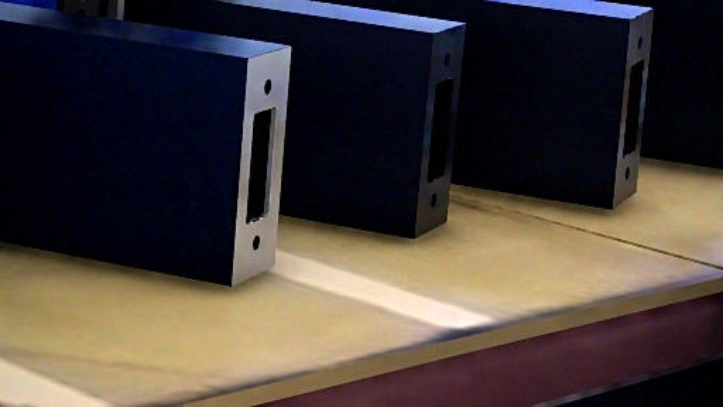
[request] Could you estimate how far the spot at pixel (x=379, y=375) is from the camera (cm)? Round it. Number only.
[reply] 71
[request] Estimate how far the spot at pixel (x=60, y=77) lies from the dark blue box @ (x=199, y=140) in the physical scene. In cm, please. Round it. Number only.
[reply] 5
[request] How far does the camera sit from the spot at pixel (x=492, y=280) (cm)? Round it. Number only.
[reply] 80
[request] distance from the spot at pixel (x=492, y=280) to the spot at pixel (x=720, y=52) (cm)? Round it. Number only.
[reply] 23
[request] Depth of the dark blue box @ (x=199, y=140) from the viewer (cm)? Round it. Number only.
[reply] 76
